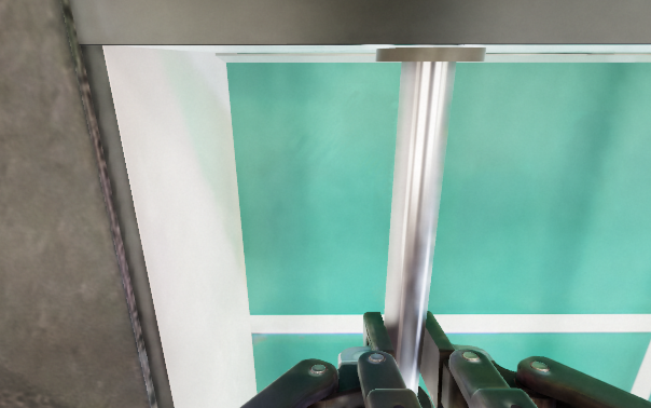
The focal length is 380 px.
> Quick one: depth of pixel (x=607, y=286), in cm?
23.0 centimetres.
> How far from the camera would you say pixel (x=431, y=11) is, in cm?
7.9 centimetres.
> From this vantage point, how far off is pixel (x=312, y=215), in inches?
8.4 inches.
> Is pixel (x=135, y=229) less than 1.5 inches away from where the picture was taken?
No.
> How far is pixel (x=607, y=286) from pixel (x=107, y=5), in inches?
10.9 inches.
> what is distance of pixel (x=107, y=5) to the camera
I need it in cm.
7.9 centimetres.
